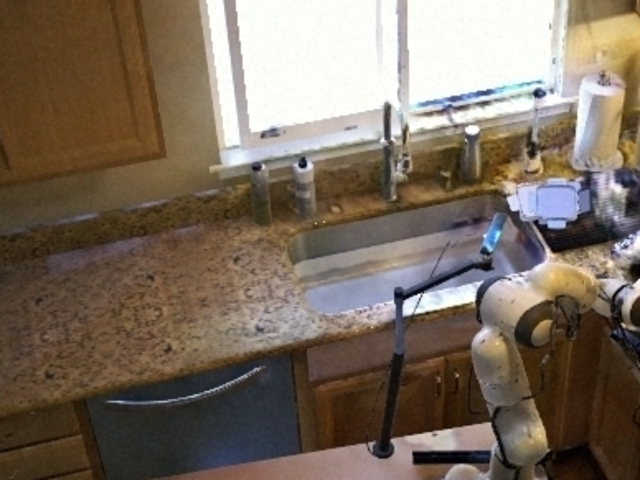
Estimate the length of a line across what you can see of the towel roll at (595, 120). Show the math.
Actual size ≈ 13.8 cm
Edge pixels: (577, 118), (619, 123)
Size in the image = √((619 - 577)² + (123 - 118)²) = 42 px
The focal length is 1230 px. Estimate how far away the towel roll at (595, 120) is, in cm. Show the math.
Depth = focal length · actual size / size in the image = 1230 · 13.8 / 42 = 404.1 cm
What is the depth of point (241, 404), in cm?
361.7
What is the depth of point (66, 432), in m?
3.49
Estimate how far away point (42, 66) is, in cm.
309.0
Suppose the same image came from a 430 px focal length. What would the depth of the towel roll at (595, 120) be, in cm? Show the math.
Depth = focal length · actual size / size in the image = 430 · 13.8 / 42 = 141.3 cm
